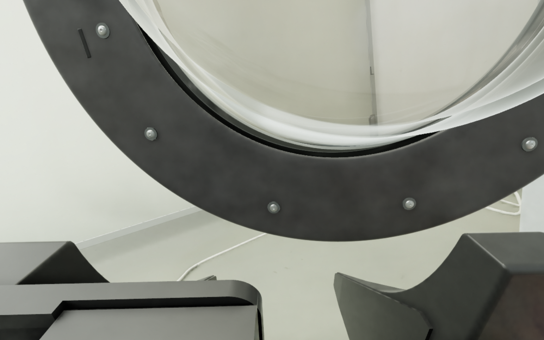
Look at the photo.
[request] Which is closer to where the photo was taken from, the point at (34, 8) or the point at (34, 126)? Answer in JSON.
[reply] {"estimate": "point at (34, 8)"}
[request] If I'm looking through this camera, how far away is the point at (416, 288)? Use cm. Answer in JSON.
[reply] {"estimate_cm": 6.7}
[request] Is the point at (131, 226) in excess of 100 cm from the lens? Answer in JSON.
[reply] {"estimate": false}
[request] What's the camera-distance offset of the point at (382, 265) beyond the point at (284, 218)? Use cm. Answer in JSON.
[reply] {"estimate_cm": 30.9}
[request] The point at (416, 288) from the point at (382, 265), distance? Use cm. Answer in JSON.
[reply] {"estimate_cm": 51.1}
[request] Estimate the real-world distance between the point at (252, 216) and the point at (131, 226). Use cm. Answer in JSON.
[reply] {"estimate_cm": 69.5}
